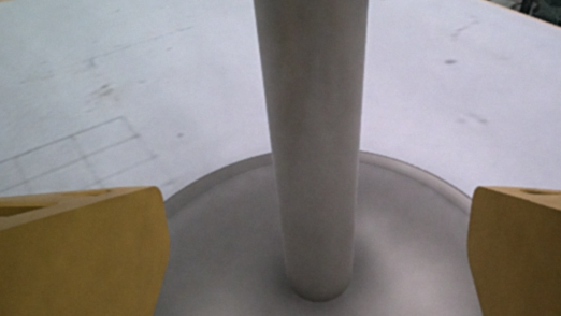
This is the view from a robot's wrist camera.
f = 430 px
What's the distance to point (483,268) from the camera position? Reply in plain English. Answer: That's 68 mm.
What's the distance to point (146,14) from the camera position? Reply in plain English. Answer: That's 317 mm.
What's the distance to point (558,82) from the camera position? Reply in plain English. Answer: That's 223 mm.
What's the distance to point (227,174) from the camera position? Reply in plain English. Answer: That's 184 mm.
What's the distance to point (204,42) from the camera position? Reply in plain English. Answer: That's 280 mm.
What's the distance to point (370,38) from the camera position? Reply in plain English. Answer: That's 273 mm.
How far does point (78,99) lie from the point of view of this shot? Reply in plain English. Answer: That's 239 mm.
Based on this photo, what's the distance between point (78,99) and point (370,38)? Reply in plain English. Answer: approx 174 mm
